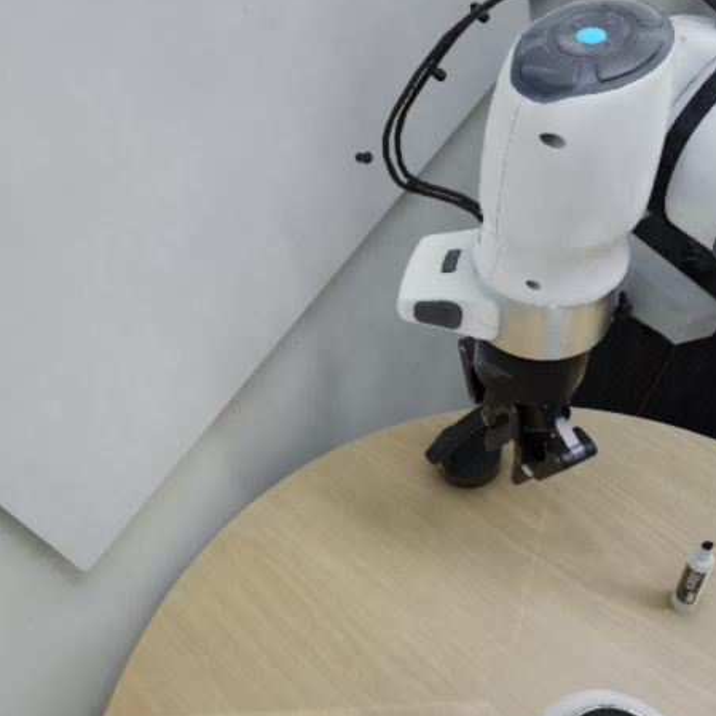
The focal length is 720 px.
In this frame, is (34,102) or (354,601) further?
(354,601)

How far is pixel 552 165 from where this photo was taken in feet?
1.150

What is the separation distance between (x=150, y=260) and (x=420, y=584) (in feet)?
1.254

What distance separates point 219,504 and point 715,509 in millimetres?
490

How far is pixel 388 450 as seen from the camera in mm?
777

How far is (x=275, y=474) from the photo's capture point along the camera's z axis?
0.866m

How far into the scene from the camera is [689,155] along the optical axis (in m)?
0.382

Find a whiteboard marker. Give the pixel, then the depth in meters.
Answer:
[700,563], 0.552 meters

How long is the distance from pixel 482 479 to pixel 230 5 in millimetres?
470

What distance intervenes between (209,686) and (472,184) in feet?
2.405

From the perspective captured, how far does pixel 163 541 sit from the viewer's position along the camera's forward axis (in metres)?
0.726

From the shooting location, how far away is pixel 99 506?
0.593 metres

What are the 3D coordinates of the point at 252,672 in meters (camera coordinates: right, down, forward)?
(-0.098, 0.292, 0.652)

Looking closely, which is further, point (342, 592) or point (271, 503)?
point (271, 503)

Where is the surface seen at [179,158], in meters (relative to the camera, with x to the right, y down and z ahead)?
(-0.135, -0.149, 0.546)

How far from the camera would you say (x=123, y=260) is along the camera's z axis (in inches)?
20.93

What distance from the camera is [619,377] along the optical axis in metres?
1.580

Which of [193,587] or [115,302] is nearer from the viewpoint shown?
[115,302]
